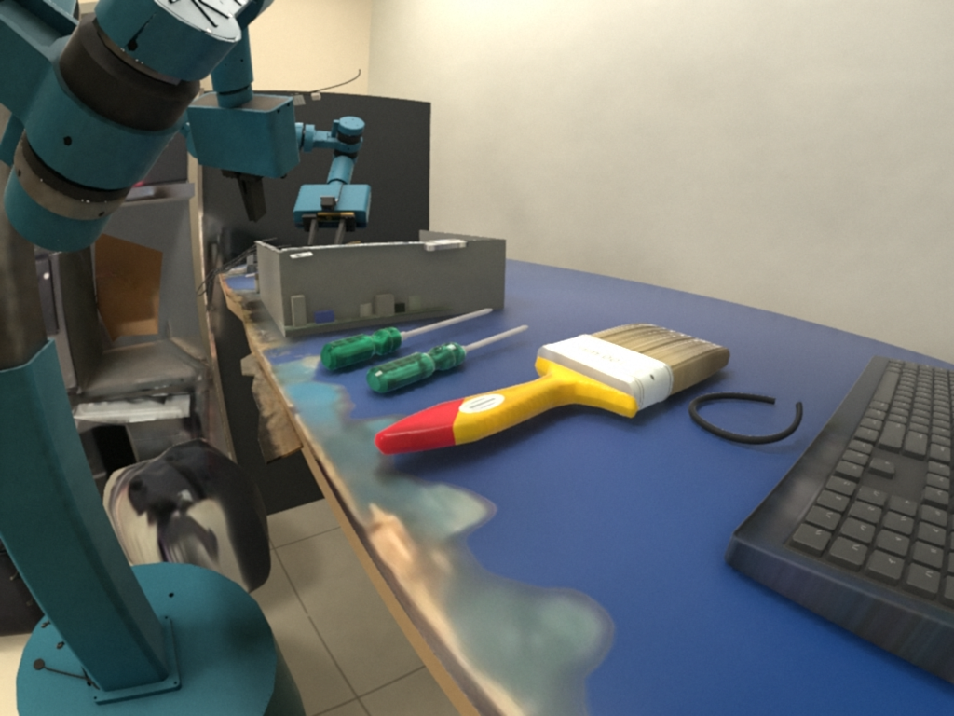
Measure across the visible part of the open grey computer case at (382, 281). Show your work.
Physical size ≈ 9.4 cm
Opposite edges: (380, 243), (385, 323)
Size in the image = √((385 − 380)² + (323 − 243)²) = 80 px
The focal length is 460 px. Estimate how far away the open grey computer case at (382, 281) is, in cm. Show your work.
Distance from the camera = focal length × physical size / size in the image = 460 × 9.4 / 80 = 54.0 cm
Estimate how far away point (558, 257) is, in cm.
108.5
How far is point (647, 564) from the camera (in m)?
0.172
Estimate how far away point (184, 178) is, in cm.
101.2
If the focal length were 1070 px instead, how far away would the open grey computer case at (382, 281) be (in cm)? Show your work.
Distance from the camera = focal length × physical size / size in the image = 1070 × 9.4 / 80 = 125.7 cm
